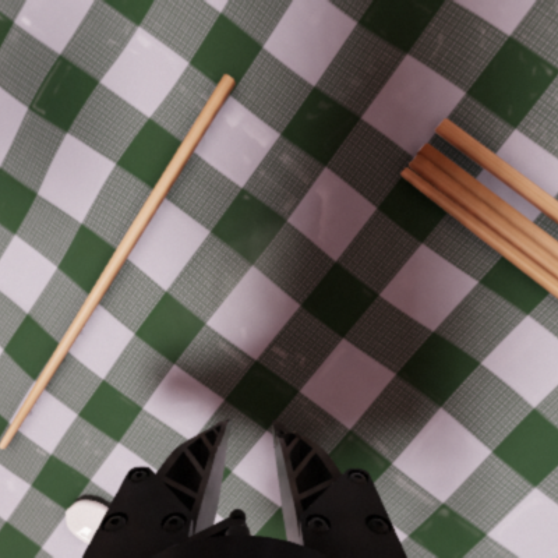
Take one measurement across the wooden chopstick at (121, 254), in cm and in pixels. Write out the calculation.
Real span: about 24.0 cm
Endpoints: (0, 449), (231, 77)
Apparent span = sqrt((231 - 0)^2 + (449 - 77)^2) = 438 px
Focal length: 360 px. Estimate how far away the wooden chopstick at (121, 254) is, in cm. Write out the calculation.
Distance from the camera = focal length * real span / apparent span = 360 * 24.0 / 438 = 19.7 cm
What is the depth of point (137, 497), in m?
0.099
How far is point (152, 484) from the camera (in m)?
0.104
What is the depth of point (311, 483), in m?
0.129
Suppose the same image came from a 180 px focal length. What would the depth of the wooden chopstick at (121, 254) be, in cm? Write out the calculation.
Distance from the camera = focal length * real span / apparent span = 180 * 24.0 / 438 = 9.9 cm
